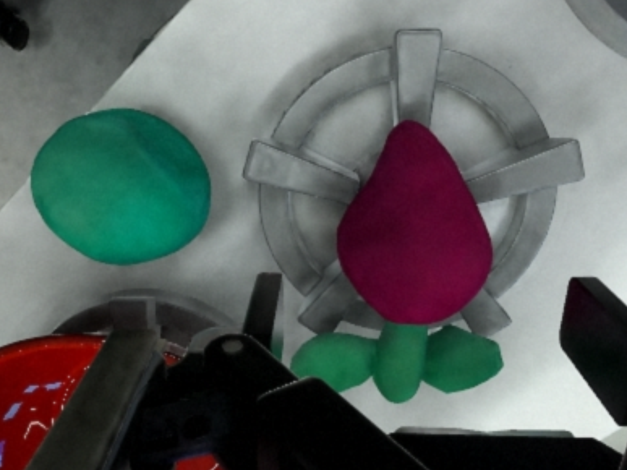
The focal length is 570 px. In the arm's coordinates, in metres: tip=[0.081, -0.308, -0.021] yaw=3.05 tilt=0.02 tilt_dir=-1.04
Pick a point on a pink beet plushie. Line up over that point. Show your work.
Pink beet plushie: pixel (412, 193)
Going straight down, the gripper lands at: (403, 250)
Offset right in the picture ≈ 0.002 m
Offset up in the picture ≈ 0.018 m
Picture right, in the arm's axes = (cos(yaw), sin(yaw)) = (cos(3.05), sin(3.05)) = (-0.996, 0.091)
Picture up, in the arm's axes = (-sin(yaw), cos(yaw)) = (-0.091, -0.996)
Move = offset right × picture right + offset up × picture up = 0.002 × (-0.996, 0.091) + 0.018 × (-0.091, -0.996) = (-0.004, -0.018) m
Target = tip + move = (0.081, -0.308) + (-0.004, -0.018) = (0.077, -0.326) m
Distance to move = √((-0.004)² + (-0.018)²) = 0.018 m
Already lined up (within 0.02 m)? 0.018 < 0.02, so yes
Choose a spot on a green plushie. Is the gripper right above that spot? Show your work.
Green plushie: pixel (106, 208)
Going straight down, the gripper lands at: (403, 250)
Offset right in the picture ≈ -0.109 m
Offset up in the picture ≈ 0.011 m
Picture right, in the arm's axes = (cos(yaw), sin(yaw)) = (cos(3.05), sin(3.05)) = (-0.996, 0.091)
Picture up, in the arm's axes = (-sin(yaw), cos(yaw)) = (-0.091, -0.996)
Move = offset right × picture right + offset up × picture up = -0.109 × (-0.996, 0.091) + 0.011 × (-0.091, -0.996) = (0.108, -0.021) m
Target = tip + move = (0.081, -0.308) + (0.108, -0.021) = (0.189, -0.329) m
Distance to move = √(0.108² + (-0.021)²) = 0.110 m
Lined up (within 0.02 m)? 0.110 ≥ 0.02, so no
